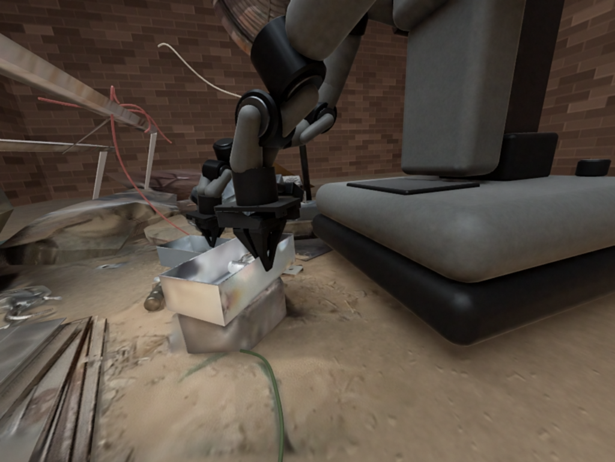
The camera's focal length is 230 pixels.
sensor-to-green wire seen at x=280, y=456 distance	203 mm.
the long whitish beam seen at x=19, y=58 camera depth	259 mm.
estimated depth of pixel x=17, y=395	228 mm.
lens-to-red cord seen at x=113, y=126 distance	560 mm.
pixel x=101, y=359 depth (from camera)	314 mm.
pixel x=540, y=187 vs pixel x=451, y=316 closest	Pixel x=451, y=316.
